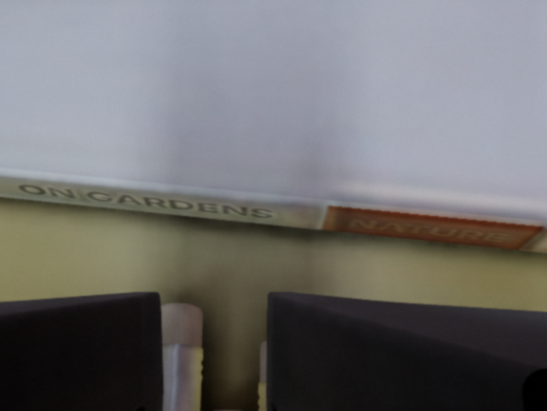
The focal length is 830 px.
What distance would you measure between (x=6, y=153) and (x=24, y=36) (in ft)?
0.06

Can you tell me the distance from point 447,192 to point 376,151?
0.037 feet

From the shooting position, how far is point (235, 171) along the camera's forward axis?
0.12 meters

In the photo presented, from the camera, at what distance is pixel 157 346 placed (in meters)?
0.09

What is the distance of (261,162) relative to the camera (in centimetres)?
11.6

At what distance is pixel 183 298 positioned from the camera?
0.12 m

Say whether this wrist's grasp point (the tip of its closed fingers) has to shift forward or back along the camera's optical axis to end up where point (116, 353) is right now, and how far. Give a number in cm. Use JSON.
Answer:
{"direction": "back", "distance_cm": 2.9}

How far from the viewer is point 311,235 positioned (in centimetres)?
12.6

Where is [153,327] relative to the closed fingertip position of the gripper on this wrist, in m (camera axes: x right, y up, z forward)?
(-0.005, 0.004, -0.010)

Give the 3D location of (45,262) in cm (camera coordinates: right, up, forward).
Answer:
(-3.4, -0.9, 12.4)

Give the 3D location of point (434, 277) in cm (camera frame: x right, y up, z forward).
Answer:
(2.4, -1.1, 12.4)

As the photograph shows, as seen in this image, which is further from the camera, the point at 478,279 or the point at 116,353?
the point at 478,279

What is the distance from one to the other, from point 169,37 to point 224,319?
4.2 centimetres

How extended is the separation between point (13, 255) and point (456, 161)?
66mm

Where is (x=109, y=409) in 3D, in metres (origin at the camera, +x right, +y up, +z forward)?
(-0.012, -0.015, 0.060)

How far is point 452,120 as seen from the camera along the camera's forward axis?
0.386ft

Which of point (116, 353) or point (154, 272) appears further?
point (154, 272)

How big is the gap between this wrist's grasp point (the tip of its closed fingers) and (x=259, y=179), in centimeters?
3.1

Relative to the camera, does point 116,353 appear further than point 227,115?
No

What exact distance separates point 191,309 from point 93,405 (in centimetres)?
6.2

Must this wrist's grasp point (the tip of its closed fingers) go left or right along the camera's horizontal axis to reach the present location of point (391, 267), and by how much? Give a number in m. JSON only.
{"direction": "right", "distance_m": 0.024}

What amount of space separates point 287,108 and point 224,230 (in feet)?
0.07

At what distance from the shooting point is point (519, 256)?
12.6 centimetres

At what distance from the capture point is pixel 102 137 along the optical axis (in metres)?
0.12

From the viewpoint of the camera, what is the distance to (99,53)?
0.394 ft
